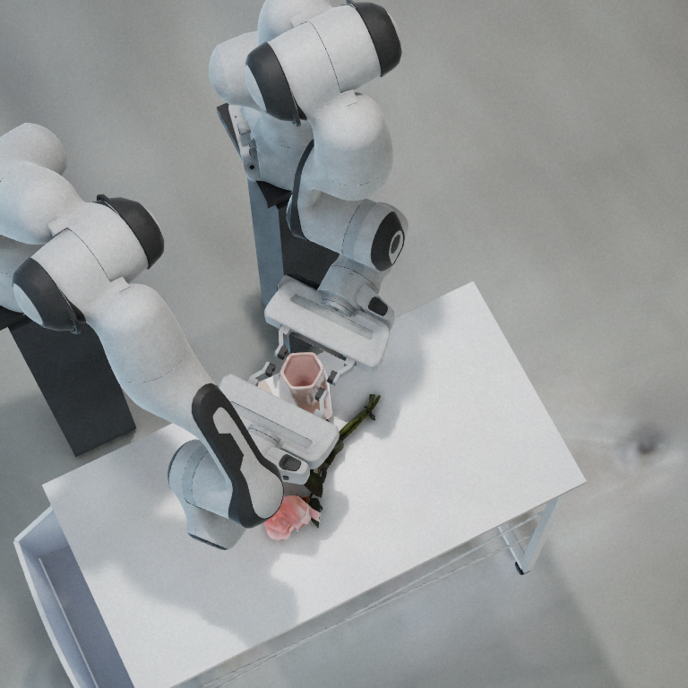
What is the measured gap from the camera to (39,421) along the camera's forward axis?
12.062 ft

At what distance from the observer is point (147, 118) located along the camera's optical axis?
3.916 m

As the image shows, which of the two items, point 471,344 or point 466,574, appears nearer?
point 471,344

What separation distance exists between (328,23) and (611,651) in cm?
166.6

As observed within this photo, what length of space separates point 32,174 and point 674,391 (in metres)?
1.757

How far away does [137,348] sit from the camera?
2.336 m

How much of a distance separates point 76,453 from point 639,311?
4.053 feet

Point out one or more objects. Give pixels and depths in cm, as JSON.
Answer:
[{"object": "rose", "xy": [301, 508], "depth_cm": 278.6}]

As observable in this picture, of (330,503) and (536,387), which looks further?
(536,387)

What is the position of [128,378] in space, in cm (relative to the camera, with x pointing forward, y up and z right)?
(237.6, -4.7, -29.3)

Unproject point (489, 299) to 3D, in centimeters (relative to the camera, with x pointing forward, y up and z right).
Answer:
(377.0, 9.6, 31.4)

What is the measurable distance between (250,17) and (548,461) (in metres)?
1.573

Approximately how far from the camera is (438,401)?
2904mm

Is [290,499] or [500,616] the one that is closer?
[290,499]

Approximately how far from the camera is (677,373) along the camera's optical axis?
3.713 m

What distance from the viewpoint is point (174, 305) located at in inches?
148.21

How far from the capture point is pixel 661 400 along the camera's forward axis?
3.693 meters

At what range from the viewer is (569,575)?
11.701 feet
